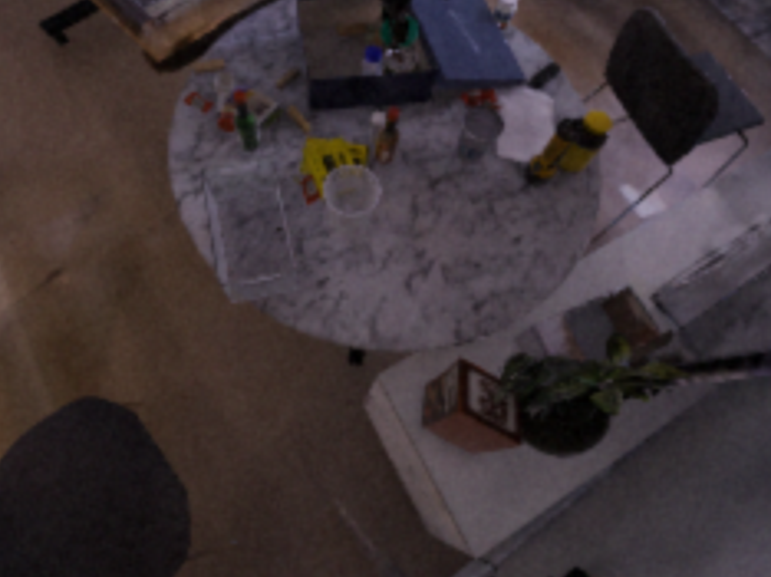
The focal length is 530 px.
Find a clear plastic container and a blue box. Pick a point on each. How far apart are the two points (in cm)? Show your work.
Clear plastic container: at (248, 222), depth ≈ 115.3 cm
Blue box: at (317, 37), depth ≈ 139.7 cm
Gap across the image ≈ 51.0 cm
Depth gap = 139.7 - 115.3 = 24.4 cm
Straight-line distance = √(gap across the image² + depth gap²) = √(51.0² + 24.4²) = 56.5 cm
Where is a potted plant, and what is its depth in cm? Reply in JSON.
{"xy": [561, 433], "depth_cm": 91.8}
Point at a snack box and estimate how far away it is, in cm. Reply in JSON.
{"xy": [469, 394], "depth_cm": 87.9}
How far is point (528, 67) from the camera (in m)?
1.41
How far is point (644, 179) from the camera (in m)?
2.19
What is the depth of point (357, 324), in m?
1.08
